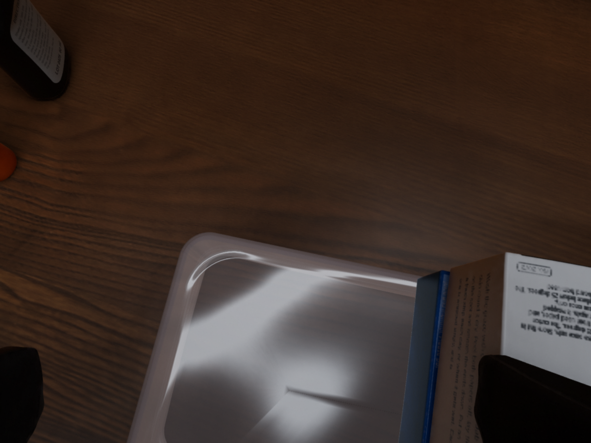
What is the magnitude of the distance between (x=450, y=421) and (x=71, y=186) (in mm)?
268

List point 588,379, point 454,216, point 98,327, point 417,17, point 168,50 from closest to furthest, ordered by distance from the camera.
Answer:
1. point 588,379
2. point 98,327
3. point 454,216
4. point 168,50
5. point 417,17

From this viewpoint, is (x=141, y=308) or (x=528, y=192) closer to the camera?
(x=141, y=308)

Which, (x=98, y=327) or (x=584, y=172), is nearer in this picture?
(x=98, y=327)

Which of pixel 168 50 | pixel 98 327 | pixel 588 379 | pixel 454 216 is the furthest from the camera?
pixel 168 50

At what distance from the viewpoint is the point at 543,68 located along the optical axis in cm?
31.4

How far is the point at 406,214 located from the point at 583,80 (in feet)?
0.64

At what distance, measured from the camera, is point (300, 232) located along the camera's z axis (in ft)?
0.88

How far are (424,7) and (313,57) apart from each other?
108mm

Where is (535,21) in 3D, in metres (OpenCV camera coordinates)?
(0.203, -0.169, 0.325)

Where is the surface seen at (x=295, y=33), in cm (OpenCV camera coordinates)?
(0.0, -15.1, 30.9)

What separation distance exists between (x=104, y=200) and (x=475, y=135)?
0.28 meters

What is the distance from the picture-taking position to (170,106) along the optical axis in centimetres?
28.7

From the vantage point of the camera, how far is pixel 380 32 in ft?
1.03

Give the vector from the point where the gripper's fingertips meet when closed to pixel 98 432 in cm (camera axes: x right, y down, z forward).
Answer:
(-11.3, 9.7, 15.9)

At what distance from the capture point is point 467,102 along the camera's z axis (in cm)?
30.2

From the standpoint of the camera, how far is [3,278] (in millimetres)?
251

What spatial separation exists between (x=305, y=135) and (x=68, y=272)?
18.9 centimetres

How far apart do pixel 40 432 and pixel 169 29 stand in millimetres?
293

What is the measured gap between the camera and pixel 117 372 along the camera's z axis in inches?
9.49

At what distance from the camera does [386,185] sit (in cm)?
28.1

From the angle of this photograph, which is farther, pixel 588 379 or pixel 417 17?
pixel 417 17

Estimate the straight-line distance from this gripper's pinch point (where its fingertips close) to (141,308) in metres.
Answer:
0.20

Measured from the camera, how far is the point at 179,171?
0.903 feet

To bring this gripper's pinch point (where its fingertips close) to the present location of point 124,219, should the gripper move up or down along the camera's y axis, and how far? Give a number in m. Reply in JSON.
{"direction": "up", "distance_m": 0.032}

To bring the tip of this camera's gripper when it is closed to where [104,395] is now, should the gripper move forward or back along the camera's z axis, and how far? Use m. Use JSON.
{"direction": "forward", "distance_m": 0.164}

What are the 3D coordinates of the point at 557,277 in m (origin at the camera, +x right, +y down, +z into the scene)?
(0.072, 0.015, 0.106)
